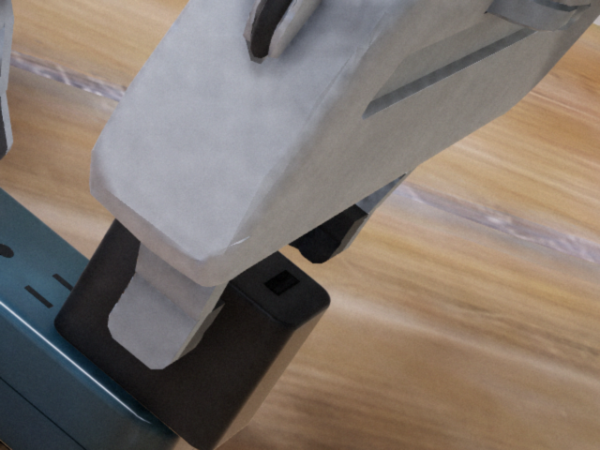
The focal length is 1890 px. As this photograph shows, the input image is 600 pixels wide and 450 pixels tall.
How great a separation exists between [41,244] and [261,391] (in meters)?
0.08

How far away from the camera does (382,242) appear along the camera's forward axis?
2.255 feet

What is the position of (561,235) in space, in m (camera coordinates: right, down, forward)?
(0.107, 0.004, 0.776)

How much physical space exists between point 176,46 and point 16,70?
305 mm

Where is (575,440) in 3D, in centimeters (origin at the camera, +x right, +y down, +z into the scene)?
(9.4, 7.4, 64.5)

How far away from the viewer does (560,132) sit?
869mm

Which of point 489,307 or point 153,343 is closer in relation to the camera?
point 153,343

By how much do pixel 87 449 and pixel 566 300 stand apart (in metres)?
0.30

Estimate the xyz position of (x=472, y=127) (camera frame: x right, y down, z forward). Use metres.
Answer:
(0.045, -0.025, 0.486)

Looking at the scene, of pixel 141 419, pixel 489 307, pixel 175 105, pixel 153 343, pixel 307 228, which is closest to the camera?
pixel 175 105

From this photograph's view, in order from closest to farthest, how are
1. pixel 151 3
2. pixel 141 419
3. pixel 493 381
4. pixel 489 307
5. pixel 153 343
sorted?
pixel 153 343
pixel 141 419
pixel 493 381
pixel 489 307
pixel 151 3

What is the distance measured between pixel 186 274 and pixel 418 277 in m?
0.32

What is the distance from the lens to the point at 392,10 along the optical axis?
341 millimetres

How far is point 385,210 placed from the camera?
0.71m

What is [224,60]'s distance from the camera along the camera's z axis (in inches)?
13.68

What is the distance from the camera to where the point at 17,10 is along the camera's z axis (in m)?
0.68

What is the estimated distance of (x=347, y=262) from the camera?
2.168ft

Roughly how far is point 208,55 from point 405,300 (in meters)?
0.32

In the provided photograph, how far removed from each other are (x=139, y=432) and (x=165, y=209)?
0.399 feet

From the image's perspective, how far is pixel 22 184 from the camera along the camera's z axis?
589 mm

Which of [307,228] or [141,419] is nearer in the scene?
[307,228]

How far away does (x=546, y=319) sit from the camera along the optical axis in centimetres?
70.7

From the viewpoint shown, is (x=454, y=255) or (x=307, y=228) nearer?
(x=307, y=228)
